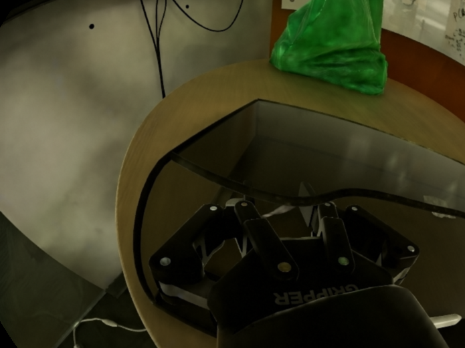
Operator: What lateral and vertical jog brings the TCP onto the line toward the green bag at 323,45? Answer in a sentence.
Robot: The end effector points straight at the green bag after shifting 12.0cm to the right and 18.3cm up.
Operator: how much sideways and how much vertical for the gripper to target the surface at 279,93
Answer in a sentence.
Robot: In its own frame, the gripper should go toward the surface at 279,93 by 4.1cm to the right and 8.4cm up.
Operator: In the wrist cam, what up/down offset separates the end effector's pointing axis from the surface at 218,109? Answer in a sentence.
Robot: To line the gripper up with the surface at 218,109 in its own frame, it must move 5.9cm up.
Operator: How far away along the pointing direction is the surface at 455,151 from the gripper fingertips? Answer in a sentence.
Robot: The along-axis distance from the fingertips to the surface at 455,151 works out to 9.1cm.
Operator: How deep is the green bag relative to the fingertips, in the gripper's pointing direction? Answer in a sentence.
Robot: The remaining forward travel before the fingers are even with the green bag is 21.2cm.
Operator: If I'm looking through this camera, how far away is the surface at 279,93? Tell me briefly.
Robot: The camera is separated from the surface at 279,93 by 36.0cm.
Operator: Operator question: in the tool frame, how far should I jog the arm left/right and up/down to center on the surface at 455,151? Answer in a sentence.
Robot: It's 39.6cm to the right and 1.9cm up in the gripper's frame.
